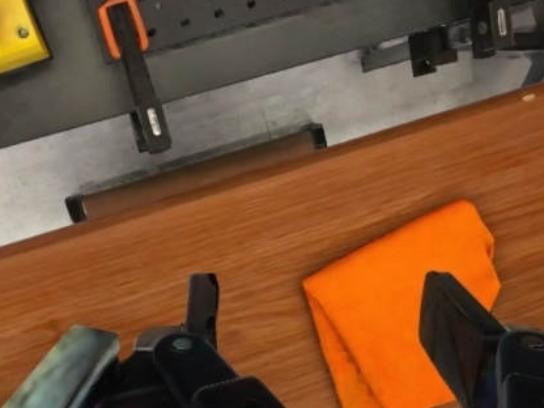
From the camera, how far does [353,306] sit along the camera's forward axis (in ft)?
1.589

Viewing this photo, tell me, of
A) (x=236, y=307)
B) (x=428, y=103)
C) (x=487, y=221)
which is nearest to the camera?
(x=236, y=307)

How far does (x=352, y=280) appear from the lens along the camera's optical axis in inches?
19.05

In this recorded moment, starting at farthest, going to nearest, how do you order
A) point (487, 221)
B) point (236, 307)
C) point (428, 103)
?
point (428, 103)
point (487, 221)
point (236, 307)

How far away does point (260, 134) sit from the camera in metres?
1.232

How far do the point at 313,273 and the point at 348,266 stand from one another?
0.095 feet

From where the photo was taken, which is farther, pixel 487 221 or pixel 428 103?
pixel 428 103

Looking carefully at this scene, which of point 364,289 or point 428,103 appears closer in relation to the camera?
point 364,289

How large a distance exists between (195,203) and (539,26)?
989 millimetres

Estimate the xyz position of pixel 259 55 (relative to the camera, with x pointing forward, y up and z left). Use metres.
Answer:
(0.457, 0.113, 0.011)

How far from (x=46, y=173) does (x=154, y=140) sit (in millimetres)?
815

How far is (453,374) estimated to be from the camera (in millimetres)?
148

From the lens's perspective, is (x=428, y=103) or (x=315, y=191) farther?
(x=428, y=103)

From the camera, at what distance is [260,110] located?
4.015 ft

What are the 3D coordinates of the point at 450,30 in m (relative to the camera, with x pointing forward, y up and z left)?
(0.513, 0.142, -0.144)

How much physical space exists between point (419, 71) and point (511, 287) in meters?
0.212

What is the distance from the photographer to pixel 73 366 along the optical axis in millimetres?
102

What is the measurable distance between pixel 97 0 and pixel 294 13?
5.82 inches

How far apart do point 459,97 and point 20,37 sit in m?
1.131

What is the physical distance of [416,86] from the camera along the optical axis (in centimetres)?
130.5

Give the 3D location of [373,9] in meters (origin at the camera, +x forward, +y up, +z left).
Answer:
(0.475, 0.149, -0.076)

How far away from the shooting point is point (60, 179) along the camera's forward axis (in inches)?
44.79

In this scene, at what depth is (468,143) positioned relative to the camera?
20.05 inches
